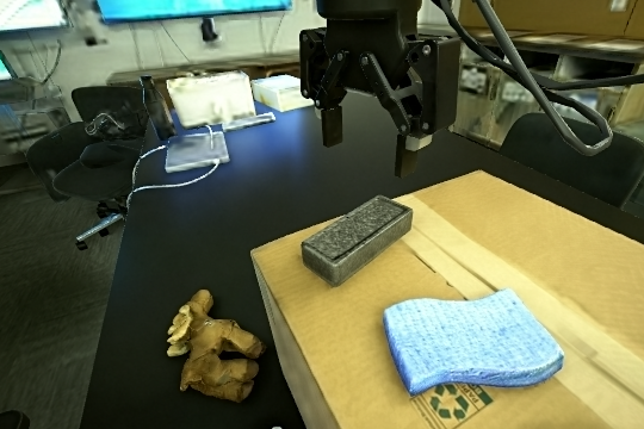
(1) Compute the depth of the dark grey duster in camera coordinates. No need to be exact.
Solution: Approx. 1 foot
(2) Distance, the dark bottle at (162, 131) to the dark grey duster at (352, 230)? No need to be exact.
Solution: Approx. 4 feet
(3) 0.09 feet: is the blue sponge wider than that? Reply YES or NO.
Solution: YES
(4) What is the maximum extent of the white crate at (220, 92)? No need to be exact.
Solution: Approx. 1 foot
